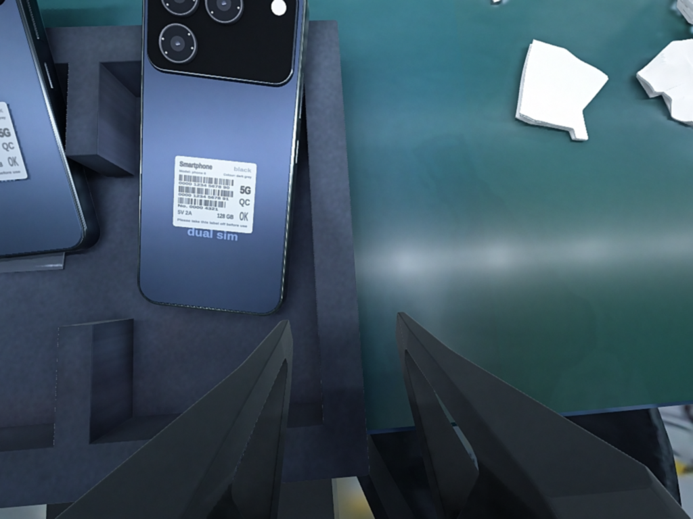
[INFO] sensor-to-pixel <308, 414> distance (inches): 5
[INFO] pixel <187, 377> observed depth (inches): 6
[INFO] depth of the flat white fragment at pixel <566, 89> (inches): 7
